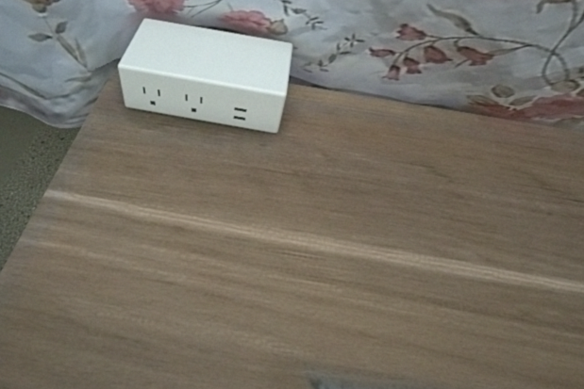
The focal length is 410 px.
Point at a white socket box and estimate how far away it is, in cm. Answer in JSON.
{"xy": [175, 70], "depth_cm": 33.1}
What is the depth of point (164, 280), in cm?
27.4
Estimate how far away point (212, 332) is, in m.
0.256
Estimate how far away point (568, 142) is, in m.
0.397
